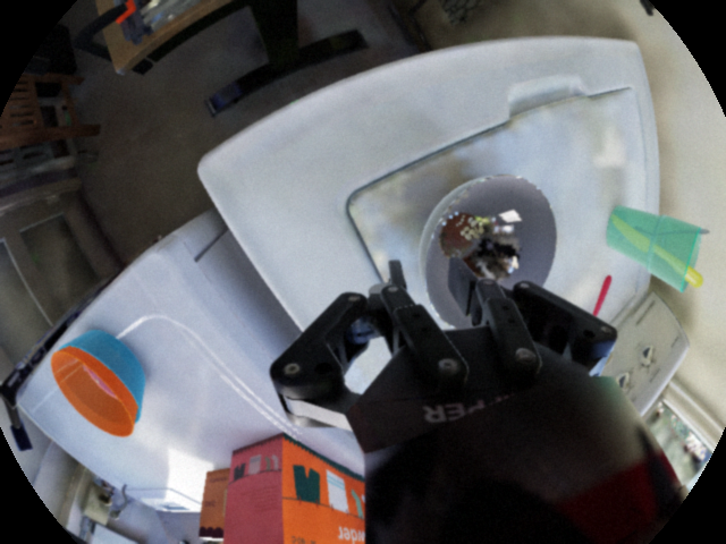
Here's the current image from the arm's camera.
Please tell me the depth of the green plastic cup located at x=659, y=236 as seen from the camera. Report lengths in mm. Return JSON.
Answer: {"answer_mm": 182}
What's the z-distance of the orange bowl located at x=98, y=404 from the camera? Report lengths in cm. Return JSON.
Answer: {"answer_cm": 18.6}
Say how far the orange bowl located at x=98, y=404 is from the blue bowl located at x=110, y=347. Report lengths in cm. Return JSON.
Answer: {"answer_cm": 10.7}
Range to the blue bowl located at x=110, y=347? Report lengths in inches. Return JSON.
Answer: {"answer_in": 7.1}
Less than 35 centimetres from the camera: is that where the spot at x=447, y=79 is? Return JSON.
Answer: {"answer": true}
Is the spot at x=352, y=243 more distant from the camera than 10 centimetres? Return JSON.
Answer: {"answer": true}
